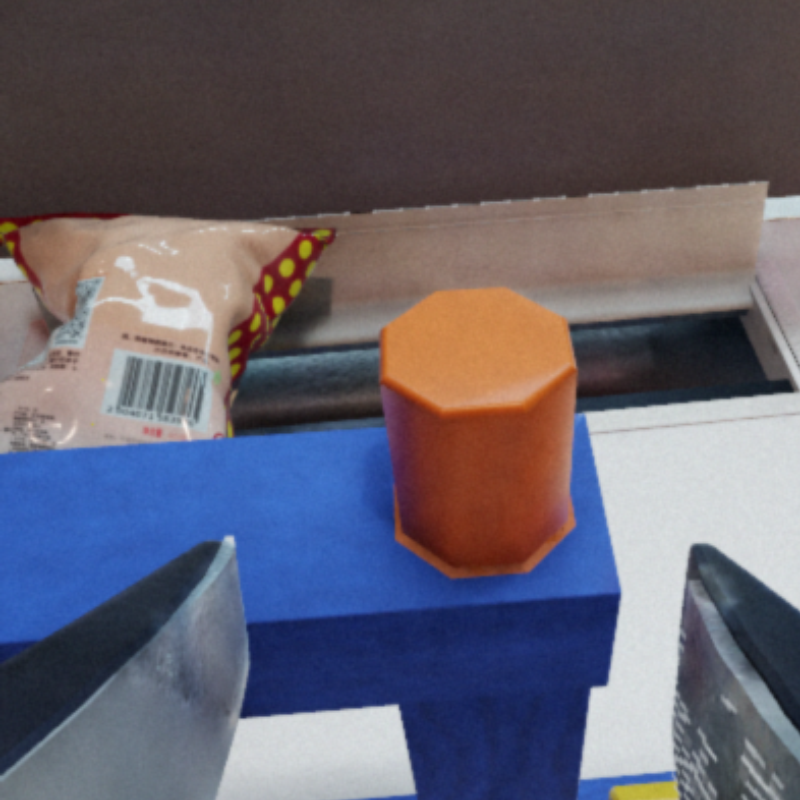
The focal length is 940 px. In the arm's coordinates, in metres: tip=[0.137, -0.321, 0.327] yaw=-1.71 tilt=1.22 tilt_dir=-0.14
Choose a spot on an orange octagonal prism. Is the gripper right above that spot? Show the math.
Orange octagonal prism: at (467, 477)
Going straight down, the gripper lands: below the image
Offset right in the image: about -0.001 m
Offset up in the image: about 0.021 m
Image right, in the arm's axes = (cos(yaw), sin(yaw)) = (cos(-1.71), sin(-1.71)) = (-0.139, -0.990)
Image up, in the arm's axes = (-sin(yaw), cos(yaw)) = (0.990, -0.139)
Move = offset right * image right + offset up * image up = -0.001 * (-0.139, -0.990) + 0.021 * (0.990, -0.139) = (0.021, -0.002) m
New position = tip + move = (0.137, -0.321) + (0.021, -0.002) = (0.158, -0.323) m
Distance to move = sqrt(0.021^2 + (-0.002)^2) = 0.021 m
Lined up (within 0.02 m)? 0.021 >= 0.02, so no
